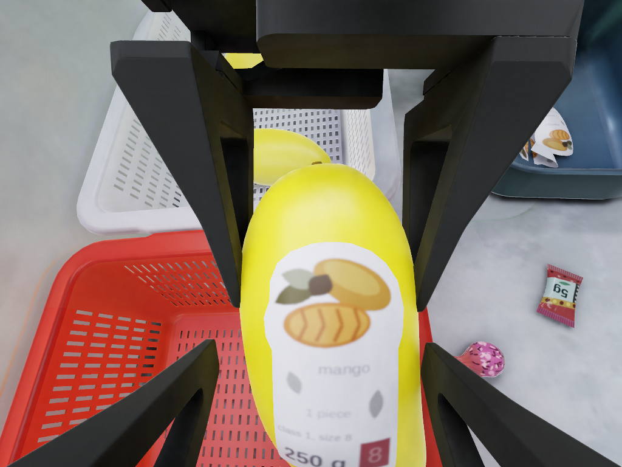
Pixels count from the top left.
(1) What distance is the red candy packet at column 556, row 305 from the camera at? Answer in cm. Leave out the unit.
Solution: 26.0
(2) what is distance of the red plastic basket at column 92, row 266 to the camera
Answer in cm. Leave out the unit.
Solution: 23.6
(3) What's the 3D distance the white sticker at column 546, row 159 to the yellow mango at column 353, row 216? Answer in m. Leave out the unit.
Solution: 0.326
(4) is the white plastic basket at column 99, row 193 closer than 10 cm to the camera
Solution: No
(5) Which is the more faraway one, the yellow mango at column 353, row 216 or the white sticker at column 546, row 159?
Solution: white sticker
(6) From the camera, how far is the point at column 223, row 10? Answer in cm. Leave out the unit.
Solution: 9.7
